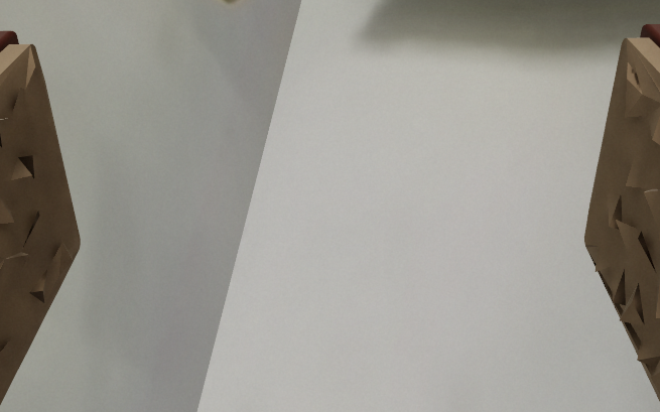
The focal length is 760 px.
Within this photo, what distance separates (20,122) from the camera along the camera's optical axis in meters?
0.064

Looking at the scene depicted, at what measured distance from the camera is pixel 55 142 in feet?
0.234

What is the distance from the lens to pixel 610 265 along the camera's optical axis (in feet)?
0.228

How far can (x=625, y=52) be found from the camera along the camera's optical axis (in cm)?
6.6

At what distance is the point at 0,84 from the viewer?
6.1 cm

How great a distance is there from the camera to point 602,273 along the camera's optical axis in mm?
73

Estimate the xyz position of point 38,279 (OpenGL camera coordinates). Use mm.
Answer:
(-26, -7, -68)

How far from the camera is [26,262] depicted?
65 millimetres

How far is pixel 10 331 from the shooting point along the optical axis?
0.203ft

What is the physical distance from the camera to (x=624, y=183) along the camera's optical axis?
66mm
